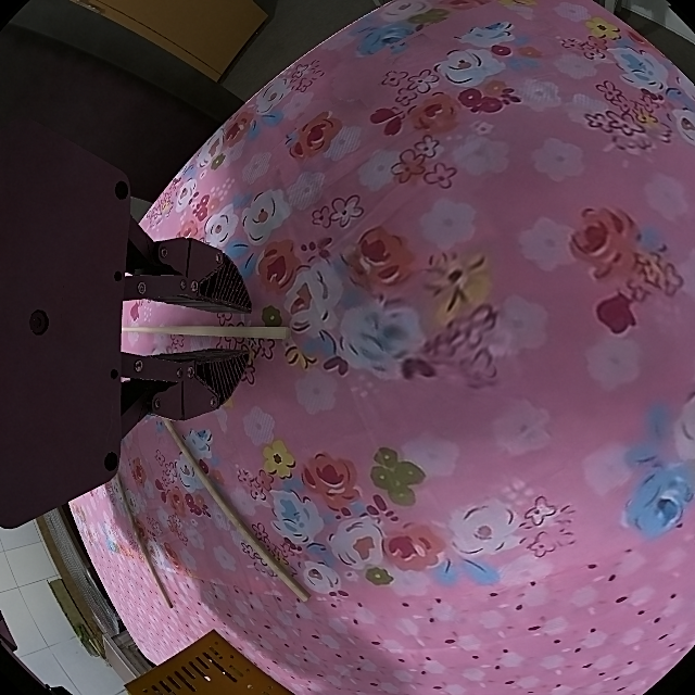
Question: Tell me the distance from the viewpoint to the spot at <265, 196>.
Answer: Approximately 19.6 cm.

Question: I want to know how far the spot at <239, 517> is from the camera.
Answer: Maybe 20.9 cm.

Question: Quick one: is the spot at <239, 517> leftward of the tool tip?
Answer: yep

Question: How far to the left or right of where the gripper is pointing is the spot at <216, 521>?
Answer: 3.9 cm left to line up with the spot at <216, 521>.

Question: how much left or right till im lined up with the spot at <265, 196>
Answer: 1.5 cm right to line up with the spot at <265, 196>.

Question: Along the tool's up/down axis, how far is the spot at <216, 521> from the gripper's pointing line?
Answer: That's 15.2 cm down, gripper frame.

